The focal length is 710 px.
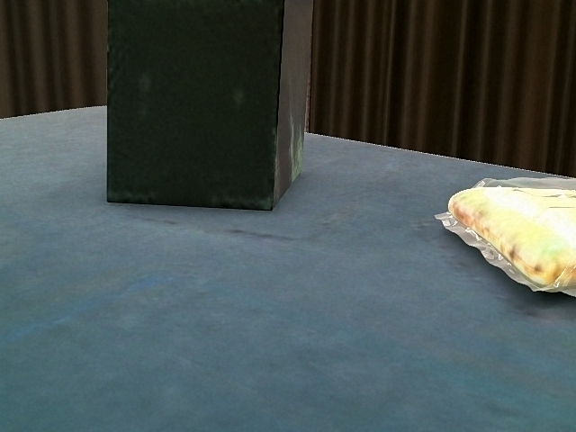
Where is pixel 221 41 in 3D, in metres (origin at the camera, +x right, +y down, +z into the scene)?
(-0.036, -0.095, 0.384)

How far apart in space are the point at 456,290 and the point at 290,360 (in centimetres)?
9.2

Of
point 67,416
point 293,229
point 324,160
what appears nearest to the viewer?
point 67,416

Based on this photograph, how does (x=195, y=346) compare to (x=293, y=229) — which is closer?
(x=195, y=346)

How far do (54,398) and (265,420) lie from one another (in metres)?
0.068

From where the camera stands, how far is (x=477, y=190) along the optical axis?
0.355 m

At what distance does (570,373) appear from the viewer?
0.235 meters

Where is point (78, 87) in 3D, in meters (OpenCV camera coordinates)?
(-0.289, -0.177, 0.977)

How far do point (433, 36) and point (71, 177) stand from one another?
53.7 centimetres

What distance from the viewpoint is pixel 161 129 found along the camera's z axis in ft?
1.320

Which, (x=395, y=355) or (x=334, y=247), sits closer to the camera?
(x=395, y=355)

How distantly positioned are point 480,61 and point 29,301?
26.19 inches

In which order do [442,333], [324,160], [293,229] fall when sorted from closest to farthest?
1. [442,333]
2. [293,229]
3. [324,160]

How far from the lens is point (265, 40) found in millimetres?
381

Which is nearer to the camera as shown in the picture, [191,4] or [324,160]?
[191,4]

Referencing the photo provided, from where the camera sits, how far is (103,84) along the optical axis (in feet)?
3.222

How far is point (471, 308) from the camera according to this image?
28.3cm

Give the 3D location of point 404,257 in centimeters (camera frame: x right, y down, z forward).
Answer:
(5.5, 2.0, 33.6)

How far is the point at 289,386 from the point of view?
228 mm

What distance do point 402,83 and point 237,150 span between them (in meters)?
0.553

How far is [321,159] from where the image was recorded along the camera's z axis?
526 millimetres

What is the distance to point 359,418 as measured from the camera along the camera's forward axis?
0.211 meters

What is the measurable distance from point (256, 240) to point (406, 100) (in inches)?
23.44
